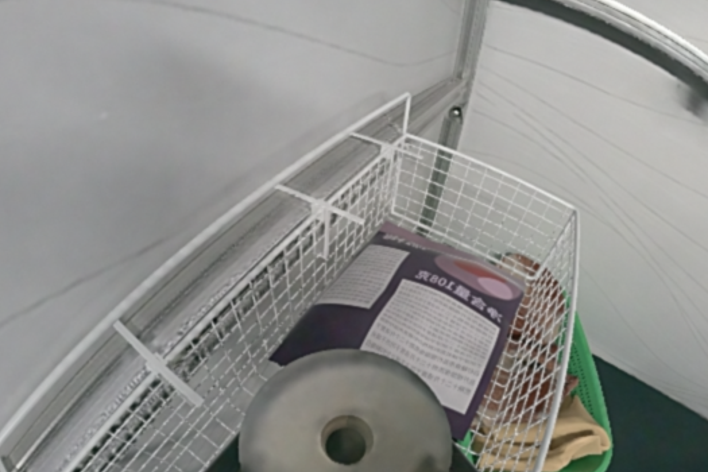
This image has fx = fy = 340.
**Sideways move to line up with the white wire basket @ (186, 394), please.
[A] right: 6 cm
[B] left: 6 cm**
B

